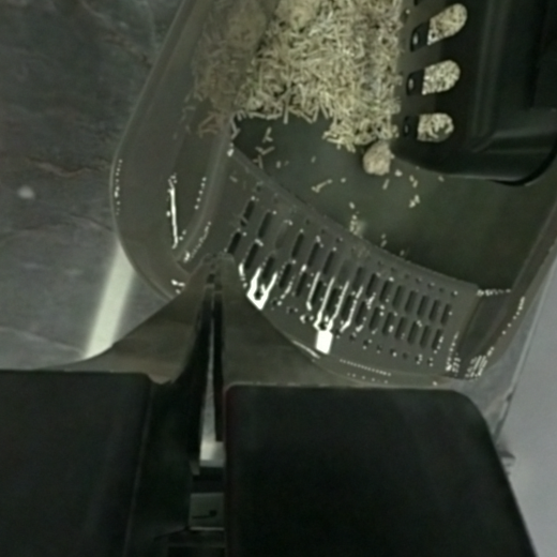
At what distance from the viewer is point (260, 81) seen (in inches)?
7.78

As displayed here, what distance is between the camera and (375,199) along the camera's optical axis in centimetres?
27.4

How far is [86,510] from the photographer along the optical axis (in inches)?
1.00

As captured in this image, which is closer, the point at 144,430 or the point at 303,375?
the point at 144,430

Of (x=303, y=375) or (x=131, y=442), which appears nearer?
(x=131, y=442)

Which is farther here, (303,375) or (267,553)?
(303,375)

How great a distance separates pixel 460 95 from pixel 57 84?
0.598 feet

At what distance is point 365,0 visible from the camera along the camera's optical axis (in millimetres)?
209

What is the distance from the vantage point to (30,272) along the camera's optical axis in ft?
0.60

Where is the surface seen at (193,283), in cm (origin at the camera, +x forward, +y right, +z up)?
(10.7, -2.7, 0.2)

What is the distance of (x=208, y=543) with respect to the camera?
9.9cm

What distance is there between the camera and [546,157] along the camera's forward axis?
110 millimetres

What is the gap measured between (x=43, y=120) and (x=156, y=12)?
0.281ft

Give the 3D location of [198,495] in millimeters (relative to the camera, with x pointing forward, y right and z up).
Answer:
(269, -58, -132)

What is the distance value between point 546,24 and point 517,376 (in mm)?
409

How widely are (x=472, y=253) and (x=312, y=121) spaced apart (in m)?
0.16

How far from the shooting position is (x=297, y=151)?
231 millimetres

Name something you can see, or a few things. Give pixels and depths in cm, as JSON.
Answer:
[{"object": "black litter scoop", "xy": [532, 13], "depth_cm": 9.3}]
